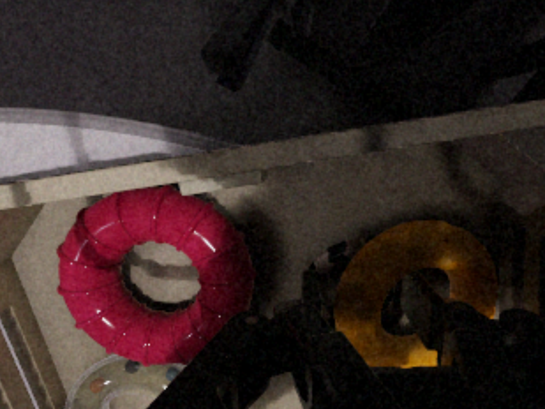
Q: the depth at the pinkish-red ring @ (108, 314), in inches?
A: About 6.6 in.
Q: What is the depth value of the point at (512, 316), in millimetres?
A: 104 mm from the camera.
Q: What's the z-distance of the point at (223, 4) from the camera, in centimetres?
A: 114.8 cm.
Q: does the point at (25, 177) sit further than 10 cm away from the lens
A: yep
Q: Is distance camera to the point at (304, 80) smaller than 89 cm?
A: nope
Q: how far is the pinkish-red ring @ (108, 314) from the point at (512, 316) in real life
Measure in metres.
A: Around 0.175 m, point to point.
